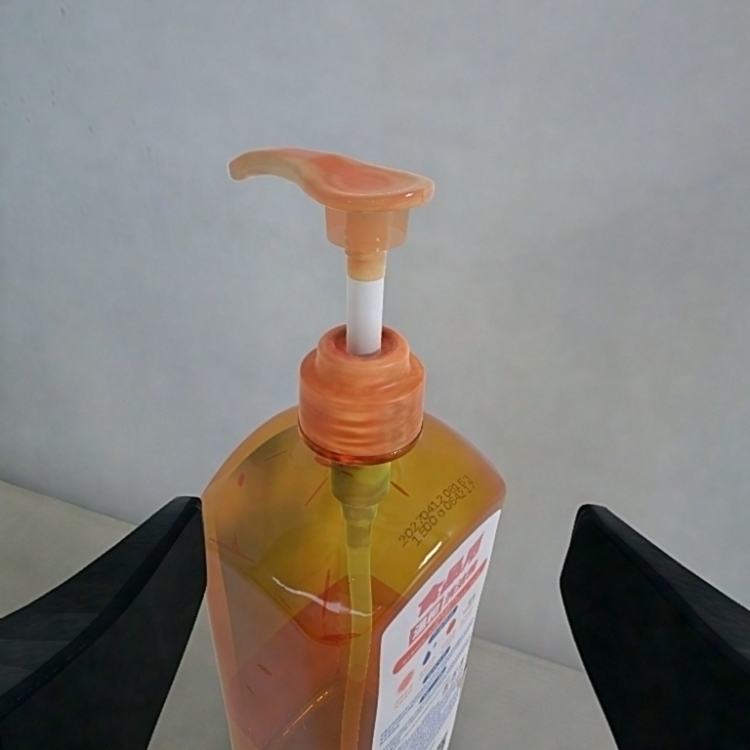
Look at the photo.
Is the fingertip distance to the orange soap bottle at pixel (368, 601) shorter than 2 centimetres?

no

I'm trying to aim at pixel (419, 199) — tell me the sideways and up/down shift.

0.6 centimetres to the right and 6.6 centimetres up

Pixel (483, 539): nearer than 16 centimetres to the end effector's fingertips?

yes

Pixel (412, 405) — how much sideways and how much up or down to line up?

0.7 centimetres to the right and 1.3 centimetres up

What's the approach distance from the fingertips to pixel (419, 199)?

about 2.8 centimetres

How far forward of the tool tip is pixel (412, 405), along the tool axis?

about 3.9 centimetres

